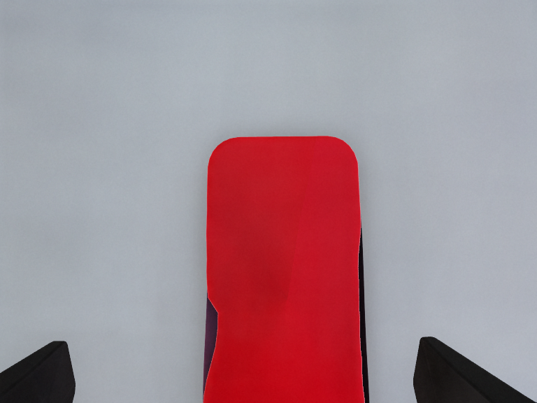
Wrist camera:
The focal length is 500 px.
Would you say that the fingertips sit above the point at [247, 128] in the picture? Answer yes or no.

no

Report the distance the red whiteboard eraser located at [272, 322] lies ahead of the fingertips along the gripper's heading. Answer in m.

0.03

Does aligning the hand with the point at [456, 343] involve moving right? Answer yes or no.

yes

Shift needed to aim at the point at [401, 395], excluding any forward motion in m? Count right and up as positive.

+0.05, -0.05

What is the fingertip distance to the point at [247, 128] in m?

0.10

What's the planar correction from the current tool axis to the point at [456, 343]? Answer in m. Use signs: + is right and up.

+0.07, -0.04

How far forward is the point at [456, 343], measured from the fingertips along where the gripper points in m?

0.04

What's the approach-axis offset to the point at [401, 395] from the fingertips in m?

0.03

